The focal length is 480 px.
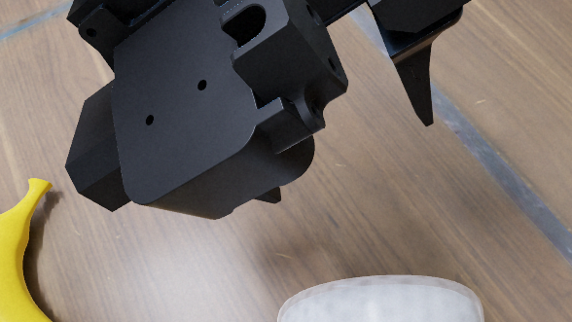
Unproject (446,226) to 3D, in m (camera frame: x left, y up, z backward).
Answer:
(-0.123, -0.050, -0.368)

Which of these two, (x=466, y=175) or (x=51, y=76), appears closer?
(x=466, y=175)

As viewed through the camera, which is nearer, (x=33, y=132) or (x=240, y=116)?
(x=240, y=116)

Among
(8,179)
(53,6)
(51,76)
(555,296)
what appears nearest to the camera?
(555,296)

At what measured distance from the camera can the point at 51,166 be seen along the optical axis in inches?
17.13

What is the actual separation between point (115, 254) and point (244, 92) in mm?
311

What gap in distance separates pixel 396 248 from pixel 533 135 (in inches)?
5.90

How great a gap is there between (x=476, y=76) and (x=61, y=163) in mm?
378

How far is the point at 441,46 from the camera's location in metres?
0.444

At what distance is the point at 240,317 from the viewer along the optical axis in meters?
0.356

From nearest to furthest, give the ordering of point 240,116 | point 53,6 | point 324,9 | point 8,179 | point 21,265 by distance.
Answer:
1. point 240,116
2. point 324,9
3. point 21,265
4. point 8,179
5. point 53,6

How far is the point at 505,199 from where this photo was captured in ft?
1.221

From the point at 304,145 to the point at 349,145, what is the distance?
0.276 m

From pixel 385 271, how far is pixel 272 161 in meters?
0.255

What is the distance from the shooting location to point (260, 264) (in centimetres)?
37.2

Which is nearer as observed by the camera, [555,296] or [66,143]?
[555,296]

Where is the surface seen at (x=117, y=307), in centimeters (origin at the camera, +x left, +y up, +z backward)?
(12.9, -11.2, -37.0)

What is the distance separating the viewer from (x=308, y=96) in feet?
0.398

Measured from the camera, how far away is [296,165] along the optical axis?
0.138 m

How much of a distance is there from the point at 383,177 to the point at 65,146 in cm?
28.7

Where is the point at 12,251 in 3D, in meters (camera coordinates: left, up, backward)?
(0.211, -0.070, -0.374)

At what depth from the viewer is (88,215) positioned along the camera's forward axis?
1.341 feet

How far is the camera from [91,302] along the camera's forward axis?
1.229 ft
